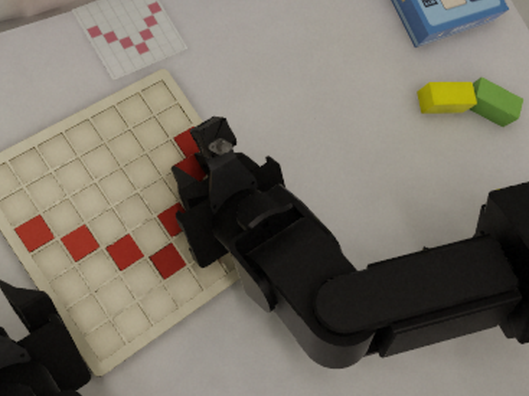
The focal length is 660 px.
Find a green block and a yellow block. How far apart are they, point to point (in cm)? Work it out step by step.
Green block: pixel (500, 101), depth ≈ 77.3 cm
Yellow block: pixel (430, 97), depth ≈ 75.2 cm
Offset across the image ≈ 8.9 cm
Depth offset = 77.3 - 75.2 = 2.1 cm
Total distance = sqrt(offset across the image^2 + depth offset^2) = sqrt(8.9^2 + 2.1^2) = 9.1 cm
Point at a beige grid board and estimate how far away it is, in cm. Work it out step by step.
Position in the image: (94, 156)
Opposite edges: (64, 119), (190, 313)
Size in pixels = sqrt((190 - 64)^2 + (313 - 119)^2) = 231 px
True size ≈ 22.4 cm
Depth = focal length * true size / size in pixels = 660 * 22.4 / 231 = 64.0 cm
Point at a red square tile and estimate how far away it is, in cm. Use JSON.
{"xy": [33, 228], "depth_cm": 60.1}
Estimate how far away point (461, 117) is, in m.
0.788
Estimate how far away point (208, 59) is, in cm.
71.1
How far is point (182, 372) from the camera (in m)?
0.614
